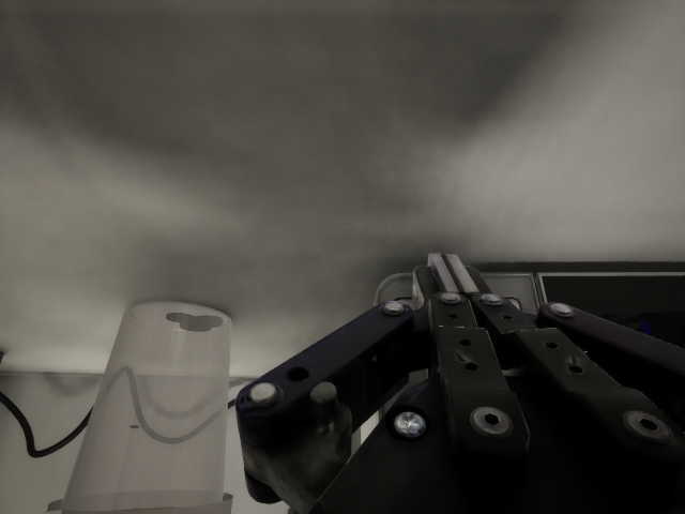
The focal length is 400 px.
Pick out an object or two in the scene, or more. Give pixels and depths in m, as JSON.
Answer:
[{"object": "power cord", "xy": [9, 406], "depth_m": 0.436}]

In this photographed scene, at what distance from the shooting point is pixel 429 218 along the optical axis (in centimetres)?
16.9

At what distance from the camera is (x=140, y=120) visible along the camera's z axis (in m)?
0.118

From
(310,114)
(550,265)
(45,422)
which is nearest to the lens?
(310,114)

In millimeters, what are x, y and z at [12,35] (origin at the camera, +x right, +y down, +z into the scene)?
(-77, -52, 93)

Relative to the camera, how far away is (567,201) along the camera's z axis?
15.7 centimetres

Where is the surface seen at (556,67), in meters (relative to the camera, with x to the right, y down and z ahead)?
(0.054, -0.048, 0.101)

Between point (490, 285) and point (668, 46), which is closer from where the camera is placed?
point (668, 46)

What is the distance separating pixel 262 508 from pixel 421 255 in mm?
473

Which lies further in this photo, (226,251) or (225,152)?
(226,251)

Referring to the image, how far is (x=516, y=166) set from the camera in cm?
13.7

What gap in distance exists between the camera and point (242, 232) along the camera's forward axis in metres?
0.180

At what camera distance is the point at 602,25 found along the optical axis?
91mm

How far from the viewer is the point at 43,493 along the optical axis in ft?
1.580

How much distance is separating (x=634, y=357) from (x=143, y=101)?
0.145 m

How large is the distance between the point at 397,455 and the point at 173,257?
0.548 ft

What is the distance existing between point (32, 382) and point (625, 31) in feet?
2.235

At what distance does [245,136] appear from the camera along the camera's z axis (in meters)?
0.124
